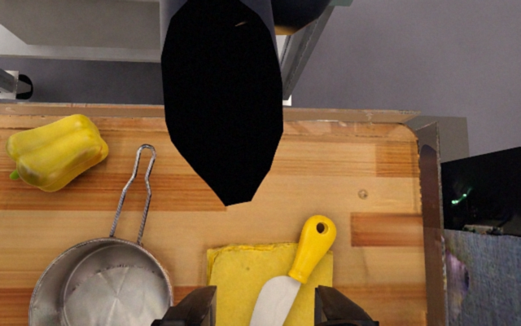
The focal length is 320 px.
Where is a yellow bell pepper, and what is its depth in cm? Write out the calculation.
Pixel: (43, 146)
Endpoints: (46, 124), (66, 184)
Size in the image = √((66 - 46)² + (184 - 124)²) = 63 px
Real size ≈ 4.8 cm
Depth = focal length × real size / size in the image = 320 × 4.8 / 63 = 24.4 cm
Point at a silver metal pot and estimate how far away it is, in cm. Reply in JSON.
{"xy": [137, 292], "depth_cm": 25.8}
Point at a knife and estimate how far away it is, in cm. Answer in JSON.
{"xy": [279, 291], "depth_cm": 25.6}
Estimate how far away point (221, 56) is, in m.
0.023
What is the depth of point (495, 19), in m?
0.926
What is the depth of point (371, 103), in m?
0.862
